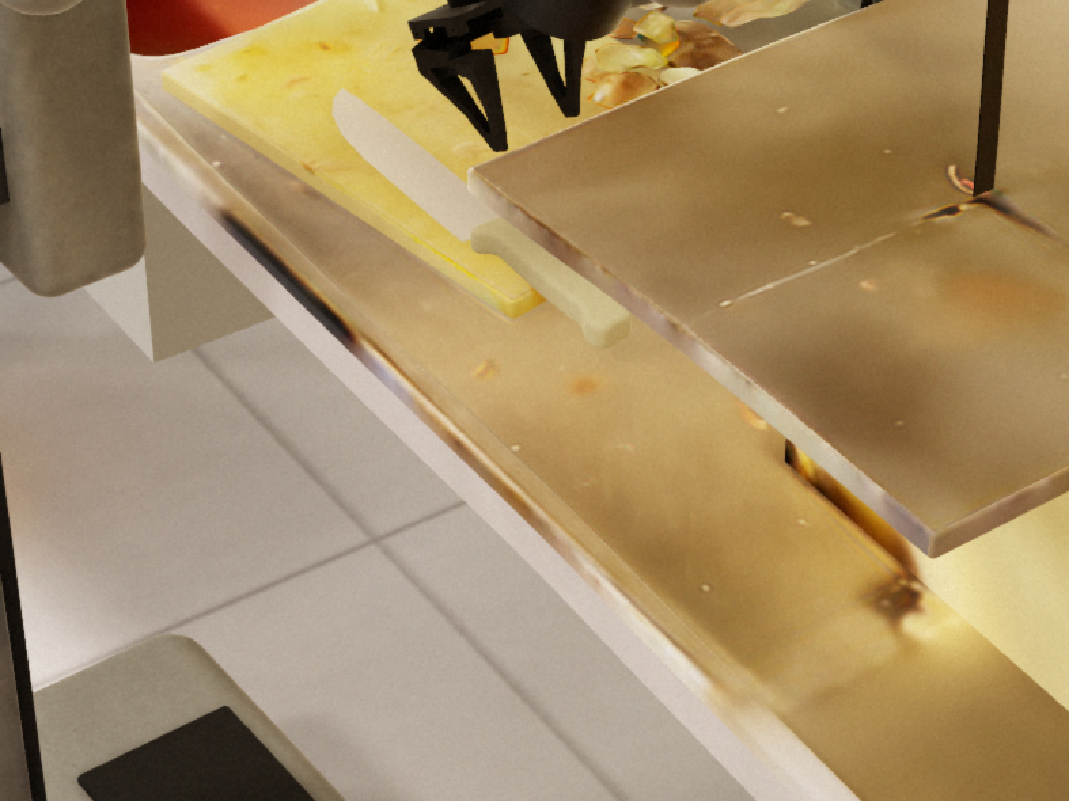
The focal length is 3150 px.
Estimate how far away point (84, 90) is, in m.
2.04
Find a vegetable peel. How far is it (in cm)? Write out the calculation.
Position in the image: (613, 53)
Endpoints: (596, 58), (664, 58)
Size in the image = 664 - 596 = 68 px
True size ~ 5.1 cm
Depth = focal length * true size / size in the image = 3150 * 5.1 / 68 = 236.2 cm
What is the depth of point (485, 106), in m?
2.11
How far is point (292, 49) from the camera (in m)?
2.38
